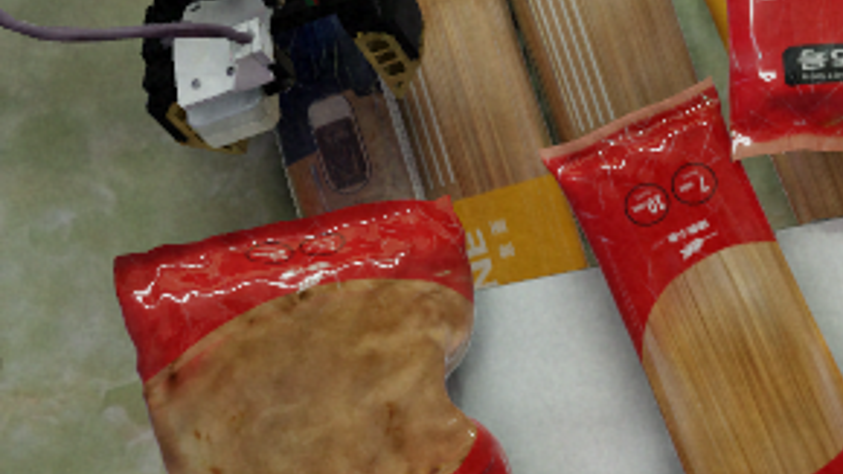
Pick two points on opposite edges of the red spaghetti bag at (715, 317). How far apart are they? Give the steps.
Real size ≈ 8.0 cm
Edges: (636, 354), (795, 281)
Apparent size = √((795 − 636)² + (354 − 281)²) = 175 px
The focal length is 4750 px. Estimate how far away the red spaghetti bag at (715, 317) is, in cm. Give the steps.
Depth = focal length × real size ÷ apparent size = 4750 × 8.0 ÷ 175 = 217.1 cm
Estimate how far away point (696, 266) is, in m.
2.179
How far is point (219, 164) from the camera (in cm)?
256.3
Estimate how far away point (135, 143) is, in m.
2.564
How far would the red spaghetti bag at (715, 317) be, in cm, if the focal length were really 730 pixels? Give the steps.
Depth = focal length × real size ÷ apparent size = 730 × 8.0 ÷ 175 = 33.4 cm
